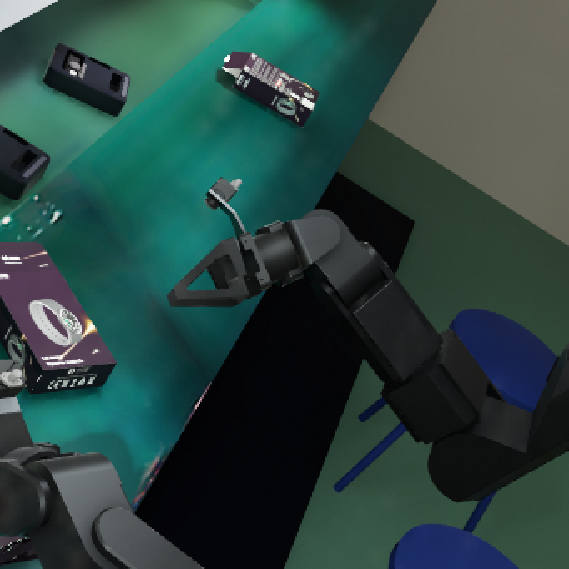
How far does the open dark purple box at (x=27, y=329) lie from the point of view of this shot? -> roughly 4.1 ft
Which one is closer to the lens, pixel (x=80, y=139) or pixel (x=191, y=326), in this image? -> pixel (x=191, y=326)
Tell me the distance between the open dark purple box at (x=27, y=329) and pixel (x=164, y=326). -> roughly 0.8 ft
